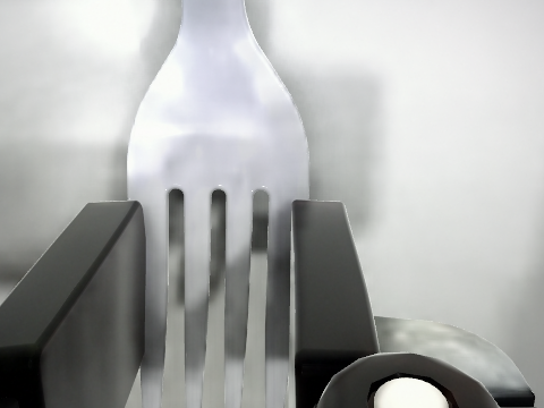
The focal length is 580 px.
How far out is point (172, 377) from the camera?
11.8 cm

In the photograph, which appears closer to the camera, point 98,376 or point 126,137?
point 98,376

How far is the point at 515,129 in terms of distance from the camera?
0.097 metres

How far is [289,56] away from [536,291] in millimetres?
64

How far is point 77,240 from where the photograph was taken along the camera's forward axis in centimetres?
6.7

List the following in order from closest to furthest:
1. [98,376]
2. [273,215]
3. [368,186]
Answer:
[98,376] < [273,215] < [368,186]

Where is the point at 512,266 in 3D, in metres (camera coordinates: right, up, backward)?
(0.045, -0.012, -0.107)

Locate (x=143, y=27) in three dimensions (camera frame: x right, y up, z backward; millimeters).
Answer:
(-20, 28, -93)

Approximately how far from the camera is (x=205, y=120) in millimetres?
80

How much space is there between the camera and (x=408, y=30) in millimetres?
92

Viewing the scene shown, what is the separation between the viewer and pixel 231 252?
0.081 meters

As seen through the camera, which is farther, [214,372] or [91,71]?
[214,372]

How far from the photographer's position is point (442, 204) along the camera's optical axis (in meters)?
0.103

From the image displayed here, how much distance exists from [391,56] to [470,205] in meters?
0.030

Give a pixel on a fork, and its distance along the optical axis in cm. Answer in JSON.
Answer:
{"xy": [217, 84], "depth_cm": 7.8}

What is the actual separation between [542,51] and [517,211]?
2.8cm

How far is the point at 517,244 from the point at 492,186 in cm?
1.3

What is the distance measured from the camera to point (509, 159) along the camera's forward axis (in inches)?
3.90
